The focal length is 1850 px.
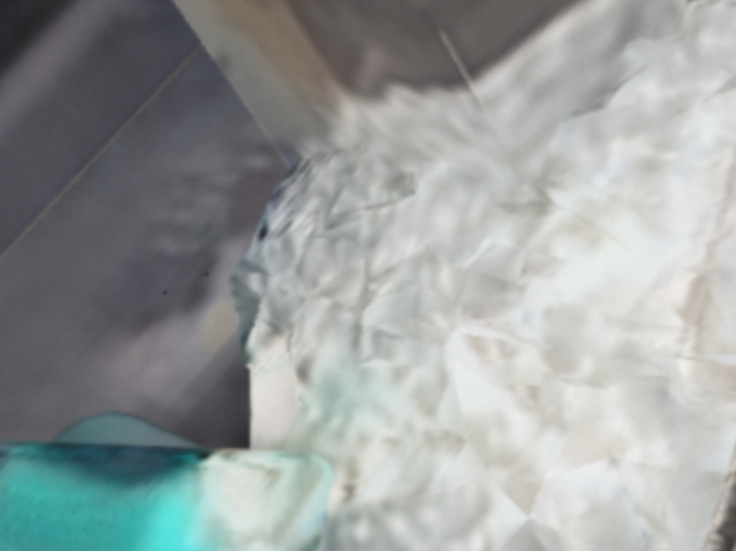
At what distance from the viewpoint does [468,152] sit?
213 mm

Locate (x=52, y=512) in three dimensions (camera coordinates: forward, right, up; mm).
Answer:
(225, -38, -29)

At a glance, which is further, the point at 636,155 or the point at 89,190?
the point at 89,190

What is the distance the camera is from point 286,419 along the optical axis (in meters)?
0.231

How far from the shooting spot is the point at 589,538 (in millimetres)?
199

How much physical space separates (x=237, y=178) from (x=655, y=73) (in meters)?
0.202

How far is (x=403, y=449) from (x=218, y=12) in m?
0.059

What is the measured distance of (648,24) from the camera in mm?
216

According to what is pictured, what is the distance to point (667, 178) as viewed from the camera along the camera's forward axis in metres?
0.198

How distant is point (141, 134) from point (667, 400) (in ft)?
0.821

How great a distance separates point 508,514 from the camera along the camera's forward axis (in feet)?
0.669

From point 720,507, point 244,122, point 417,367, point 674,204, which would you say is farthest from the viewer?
point 244,122

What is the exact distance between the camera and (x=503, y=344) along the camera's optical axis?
0.679ft

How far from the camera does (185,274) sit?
1.272ft

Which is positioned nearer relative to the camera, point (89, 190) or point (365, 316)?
point (365, 316)

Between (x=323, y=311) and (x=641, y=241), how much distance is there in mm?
49

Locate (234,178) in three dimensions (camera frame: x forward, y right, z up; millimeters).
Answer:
(401, -29, 21)

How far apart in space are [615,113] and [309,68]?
0.039 metres

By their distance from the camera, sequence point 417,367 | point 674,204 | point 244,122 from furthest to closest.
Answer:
point 244,122 > point 417,367 > point 674,204

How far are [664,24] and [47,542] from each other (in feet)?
0.318

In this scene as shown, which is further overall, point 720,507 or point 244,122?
point 244,122

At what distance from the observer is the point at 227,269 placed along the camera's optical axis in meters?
0.383

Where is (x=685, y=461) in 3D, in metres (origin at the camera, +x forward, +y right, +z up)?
(0.189, 0.032, -0.019)
